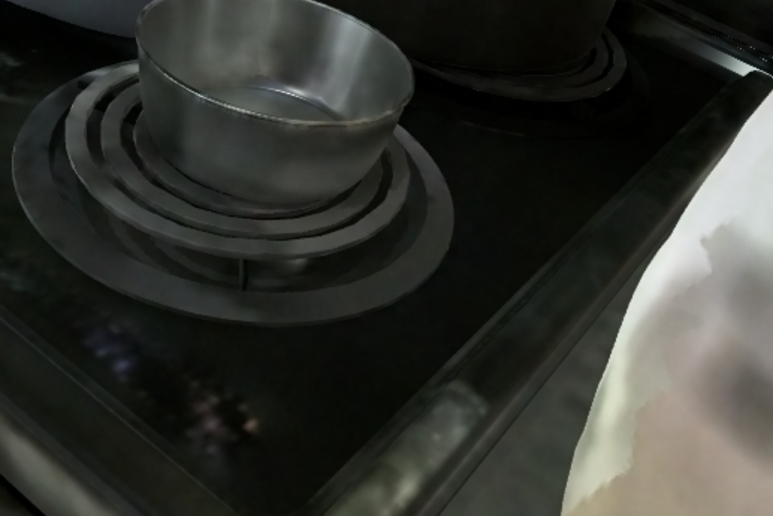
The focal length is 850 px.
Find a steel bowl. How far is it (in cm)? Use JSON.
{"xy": [204, 57], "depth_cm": 38.0}
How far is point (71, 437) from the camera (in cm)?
23.3
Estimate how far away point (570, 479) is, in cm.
25.1
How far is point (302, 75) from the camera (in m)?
0.396
